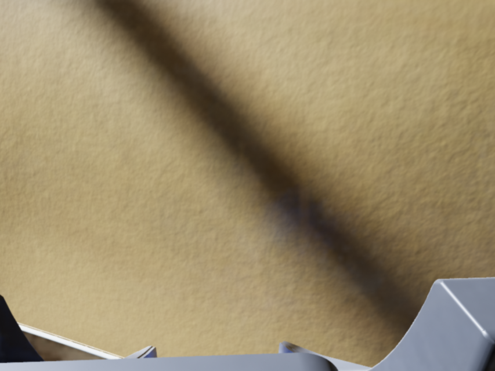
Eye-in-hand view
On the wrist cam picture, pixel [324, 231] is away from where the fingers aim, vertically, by 28 millimeters up.
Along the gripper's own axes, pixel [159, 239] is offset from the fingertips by 28 millimeters to the left, 10 millimeters up and 62 millimeters forward.
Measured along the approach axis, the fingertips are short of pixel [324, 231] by 40 millimeters.
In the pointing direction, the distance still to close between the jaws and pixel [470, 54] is 45 millimeters.
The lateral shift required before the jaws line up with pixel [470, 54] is 95 millimeters to the right.
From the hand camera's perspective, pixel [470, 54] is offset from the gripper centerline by 102 millimeters up.
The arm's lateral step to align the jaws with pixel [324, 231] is 48 millimeters to the right.
